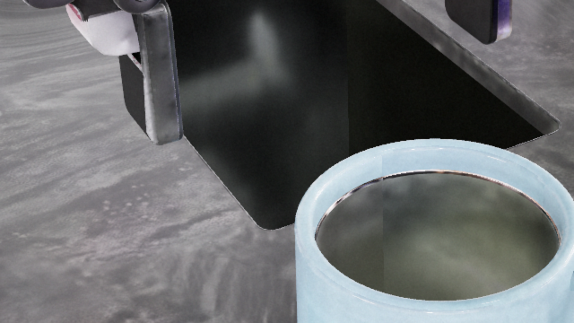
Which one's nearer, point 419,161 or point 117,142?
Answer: Point 419,161
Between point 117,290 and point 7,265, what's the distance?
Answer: 4.8 cm
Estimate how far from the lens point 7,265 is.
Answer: 51.3 cm
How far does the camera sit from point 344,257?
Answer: 42.6 cm
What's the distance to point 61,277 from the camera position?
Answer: 50.5 cm
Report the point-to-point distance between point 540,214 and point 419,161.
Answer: 4.2 cm
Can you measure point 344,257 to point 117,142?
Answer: 18.3 cm
